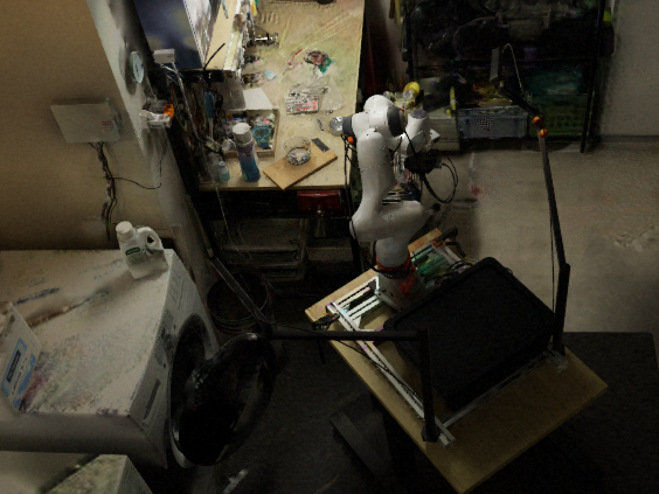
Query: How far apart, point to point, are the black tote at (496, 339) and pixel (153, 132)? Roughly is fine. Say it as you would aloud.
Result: one hundred thirty-eight centimetres
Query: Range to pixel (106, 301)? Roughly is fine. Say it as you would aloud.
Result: three hundred twenty-eight centimetres
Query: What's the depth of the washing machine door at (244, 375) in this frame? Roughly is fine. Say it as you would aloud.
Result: three hundred thirty-nine centimetres
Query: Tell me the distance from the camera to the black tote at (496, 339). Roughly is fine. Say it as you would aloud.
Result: three hundred one centimetres
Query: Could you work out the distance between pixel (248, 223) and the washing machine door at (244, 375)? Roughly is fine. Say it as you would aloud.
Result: eighty-six centimetres
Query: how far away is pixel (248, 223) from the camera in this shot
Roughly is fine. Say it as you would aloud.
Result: four hundred three centimetres
